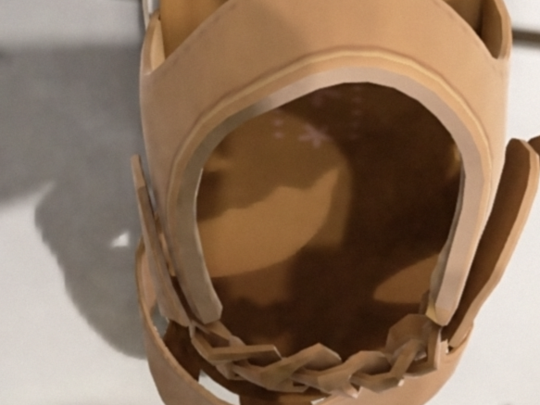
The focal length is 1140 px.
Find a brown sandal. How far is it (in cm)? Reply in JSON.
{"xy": [349, 4], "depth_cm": 14.2}
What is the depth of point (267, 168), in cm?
21.5
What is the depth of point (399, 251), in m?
0.234
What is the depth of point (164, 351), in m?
0.210
